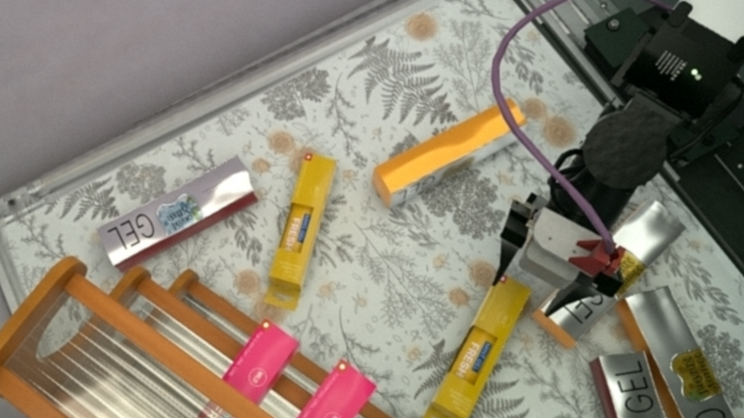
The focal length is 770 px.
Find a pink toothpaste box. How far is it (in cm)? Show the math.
Location: (262, 357)
Edges: (243, 348), (280, 375)
Span in pixels = sqrt((280 - 243)**2 + (375 - 348)**2) = 46 px
Actual span ~ 3.9 cm
Depth = focal length * actual span / span in pixels = 770 * 3.9 / 46 = 65.3 cm
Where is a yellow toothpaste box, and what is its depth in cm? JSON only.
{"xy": [450, 396], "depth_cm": 77.6}
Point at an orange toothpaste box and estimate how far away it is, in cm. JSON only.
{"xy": [462, 145], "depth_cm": 86.4}
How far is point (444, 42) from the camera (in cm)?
97.6
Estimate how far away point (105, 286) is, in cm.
87.3
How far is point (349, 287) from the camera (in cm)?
86.0
